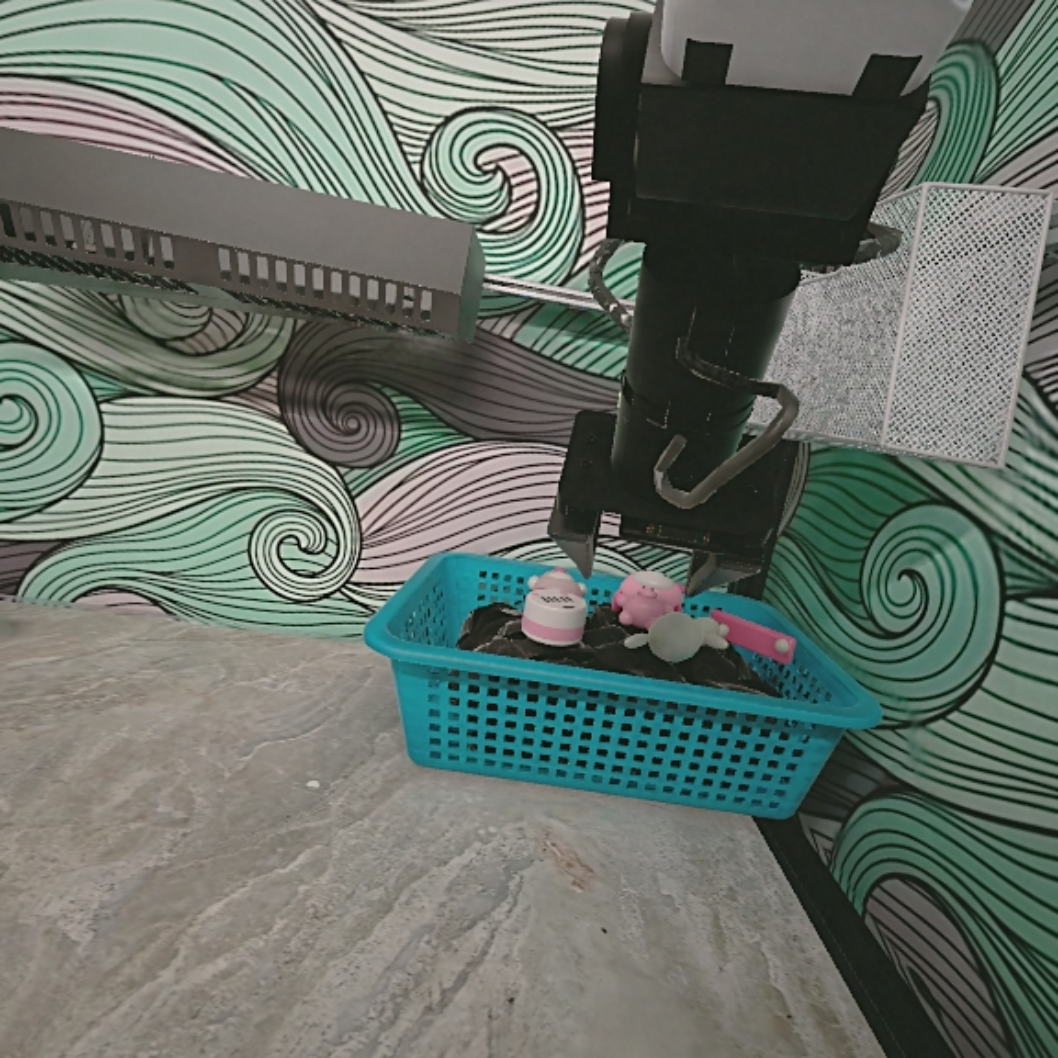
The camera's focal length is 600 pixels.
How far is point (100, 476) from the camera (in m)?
0.61
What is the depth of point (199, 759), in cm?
39.9
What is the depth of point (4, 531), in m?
0.61
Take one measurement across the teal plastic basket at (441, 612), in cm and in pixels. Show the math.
Physical size ≈ 32.7 cm
Opposite edges: (369, 648), (879, 724)
Size in pixels = √((879 - 369)² + (724 - 648)²) = 516 px
